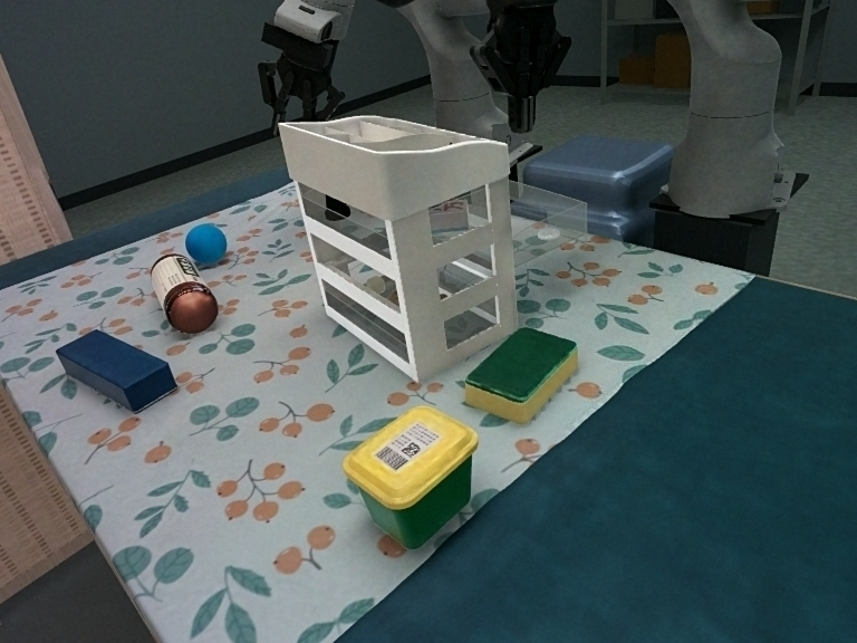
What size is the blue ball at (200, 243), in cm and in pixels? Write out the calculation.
True size ≈ 6.3 cm
Edges: (185, 243), (227, 243)
Size in pixels = 227 − 185 = 42 px
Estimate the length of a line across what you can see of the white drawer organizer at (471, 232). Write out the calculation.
True size ≈ 32.7 cm
Edges: (277, 124), (516, 304)
Size in pixels = √((516 − 277)² + (304 − 124)²) = 299 px
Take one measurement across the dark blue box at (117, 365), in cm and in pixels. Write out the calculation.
True size ≈ 6.5 cm
Edges: (101, 395), (130, 344)
Size in pixels = √((130 − 101)² + (395 − 344)²) = 59 px
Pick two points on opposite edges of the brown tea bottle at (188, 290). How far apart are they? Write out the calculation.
True size ≈ 6.3 cm
Edges: (160, 304), (205, 282)
Size in pixels = √((205 − 160)² + (304 − 282)²) = 50 px
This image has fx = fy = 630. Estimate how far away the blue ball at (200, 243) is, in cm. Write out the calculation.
Distance from the camera = focal length × true size / size in pixels = 630 × 6.3 / 42 = 94.5 cm
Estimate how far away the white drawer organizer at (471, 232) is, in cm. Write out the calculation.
Distance from the camera = focal length × true size / size in pixels = 630 × 32.7 / 299 = 68.9 cm
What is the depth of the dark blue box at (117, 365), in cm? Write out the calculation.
Distance from the camera = focal length × true size / size in pixels = 630 × 6.5 / 59 = 69.4 cm
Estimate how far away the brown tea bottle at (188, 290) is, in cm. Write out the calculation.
Distance from the camera = focal length × true size / size in pixels = 630 × 6.3 / 50 = 79.4 cm
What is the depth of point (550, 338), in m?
0.652
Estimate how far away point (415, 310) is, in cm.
62.7
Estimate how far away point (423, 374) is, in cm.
66.5
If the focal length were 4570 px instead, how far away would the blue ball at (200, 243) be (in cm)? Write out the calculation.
Distance from the camera = focal length × true size / size in pixels = 4570 × 6.3 / 42 = 685.5 cm
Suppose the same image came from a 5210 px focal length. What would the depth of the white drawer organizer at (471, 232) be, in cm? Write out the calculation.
Distance from the camera = focal length × true size / size in pixels = 5210 × 32.7 / 299 = 569.8 cm
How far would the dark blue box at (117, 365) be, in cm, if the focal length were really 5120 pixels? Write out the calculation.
Distance from the camera = focal length × true size / size in pixels = 5120 × 6.5 / 59 = 564.1 cm
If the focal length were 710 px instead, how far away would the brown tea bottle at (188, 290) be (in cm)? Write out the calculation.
Distance from the camera = focal length × true size / size in pixels = 710 × 6.3 / 50 = 89.5 cm
